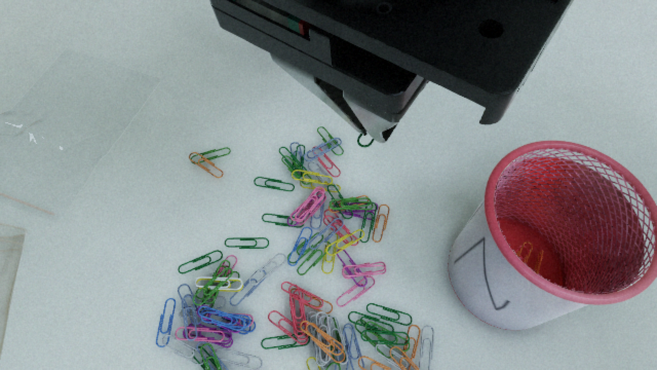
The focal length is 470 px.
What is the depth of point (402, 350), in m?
0.297
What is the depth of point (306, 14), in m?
0.119
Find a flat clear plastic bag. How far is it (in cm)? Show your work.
Position in the image: (41, 162)
Edges: (4, 203), (107, 60)
Size in pixels = √((107 − 4)² + (203 − 60)²) = 176 px
Actual size ≈ 14.3 cm
Depth = focal length × actual size / size in pixels = 470 × 14.3 / 176 = 38.2 cm
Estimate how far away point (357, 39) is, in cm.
11.5
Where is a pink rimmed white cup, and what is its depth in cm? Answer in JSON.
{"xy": [604, 222], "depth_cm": 28.2}
